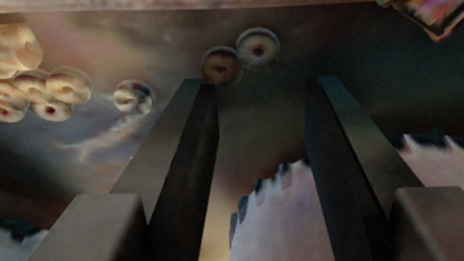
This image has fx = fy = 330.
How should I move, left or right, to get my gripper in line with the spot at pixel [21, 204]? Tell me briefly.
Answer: left
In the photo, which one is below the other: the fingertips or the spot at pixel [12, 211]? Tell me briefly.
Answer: In the photo, the spot at pixel [12, 211] is below the fingertips.
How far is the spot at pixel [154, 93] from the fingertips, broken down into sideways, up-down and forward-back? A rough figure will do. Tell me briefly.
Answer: Approximately 1 inch left, 0 inches up and 0 inches forward.
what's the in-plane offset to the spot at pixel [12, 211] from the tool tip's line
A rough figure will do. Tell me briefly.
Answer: Go 3 inches left and 2 inches down.
